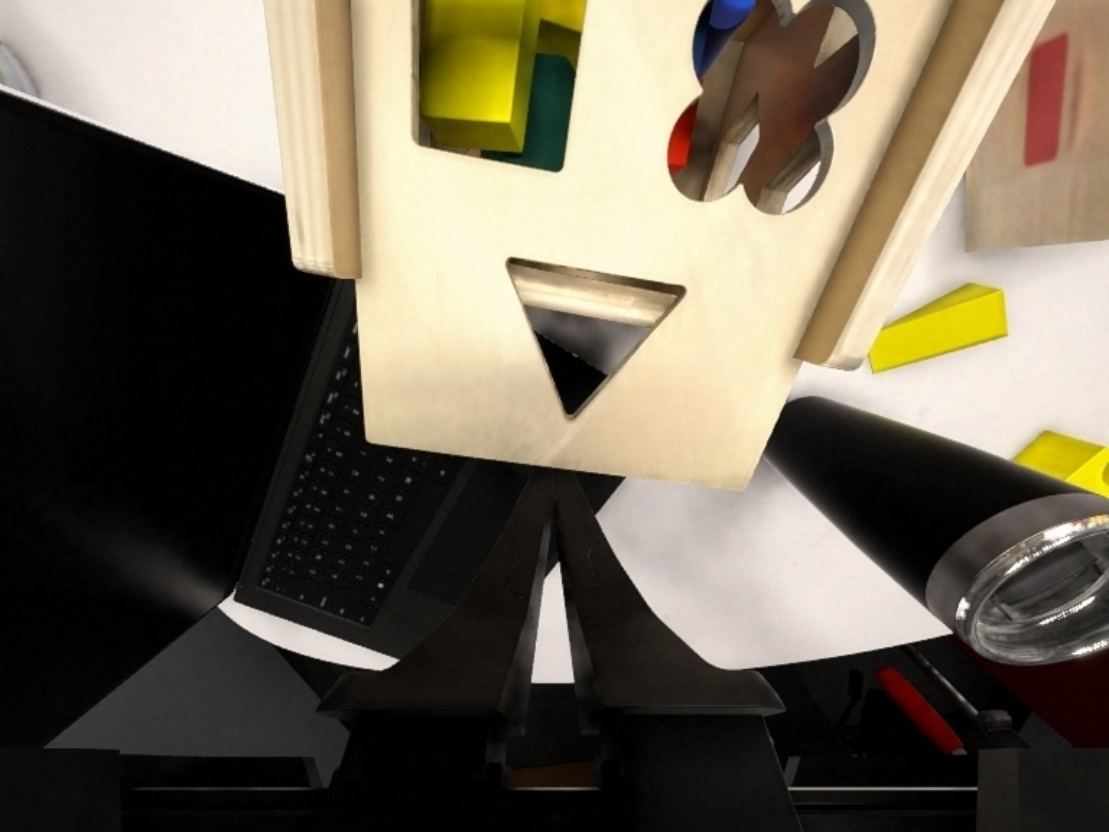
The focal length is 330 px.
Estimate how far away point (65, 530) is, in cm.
13.8
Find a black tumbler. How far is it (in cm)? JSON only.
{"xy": [903, 509], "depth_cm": 14.0}
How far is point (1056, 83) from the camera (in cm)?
14.4
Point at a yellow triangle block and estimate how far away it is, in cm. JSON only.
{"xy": [911, 334], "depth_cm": 20.9}
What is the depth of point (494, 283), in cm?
8.5
